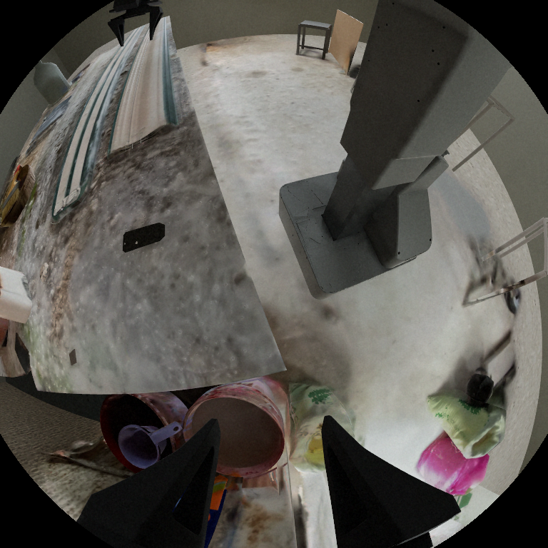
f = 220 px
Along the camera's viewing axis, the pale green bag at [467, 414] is 23.3 inches out.
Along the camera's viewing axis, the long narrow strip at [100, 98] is 14.3 inches out.
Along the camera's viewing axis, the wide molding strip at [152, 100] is 12.7 inches out.
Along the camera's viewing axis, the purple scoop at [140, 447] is 18.0 inches out.
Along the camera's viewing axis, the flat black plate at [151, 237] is 10.0 inches out.
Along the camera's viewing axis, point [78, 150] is 12.1 inches out.
